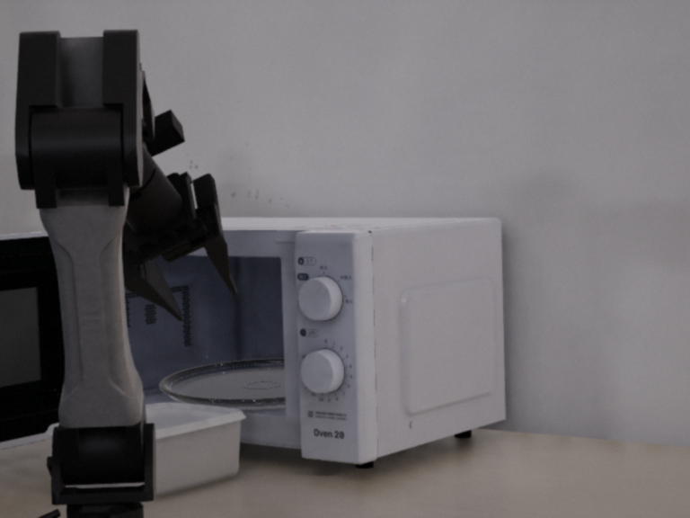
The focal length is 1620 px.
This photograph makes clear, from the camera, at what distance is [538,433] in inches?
75.18

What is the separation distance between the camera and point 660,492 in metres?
1.574

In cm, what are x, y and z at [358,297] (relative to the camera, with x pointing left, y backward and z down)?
(-1.4, -165.8, 3.9)

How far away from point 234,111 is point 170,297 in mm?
579

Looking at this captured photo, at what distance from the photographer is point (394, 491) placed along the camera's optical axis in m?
1.613

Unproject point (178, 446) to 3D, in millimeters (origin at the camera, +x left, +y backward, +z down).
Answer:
(168, -1631, 189)

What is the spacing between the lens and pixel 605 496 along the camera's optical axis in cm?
156.1

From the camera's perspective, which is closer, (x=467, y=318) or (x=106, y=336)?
(x=106, y=336)

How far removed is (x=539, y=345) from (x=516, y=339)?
0.032 meters

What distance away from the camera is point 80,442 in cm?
130.7

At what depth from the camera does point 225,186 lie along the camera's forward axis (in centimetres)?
216.2

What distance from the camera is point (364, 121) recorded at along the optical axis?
2024 millimetres

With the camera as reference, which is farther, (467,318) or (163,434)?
(467,318)

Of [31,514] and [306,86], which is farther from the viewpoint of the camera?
[306,86]

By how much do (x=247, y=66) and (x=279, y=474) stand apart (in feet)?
2.085

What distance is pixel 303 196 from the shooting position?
2.088 meters

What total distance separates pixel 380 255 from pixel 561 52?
0.360 meters
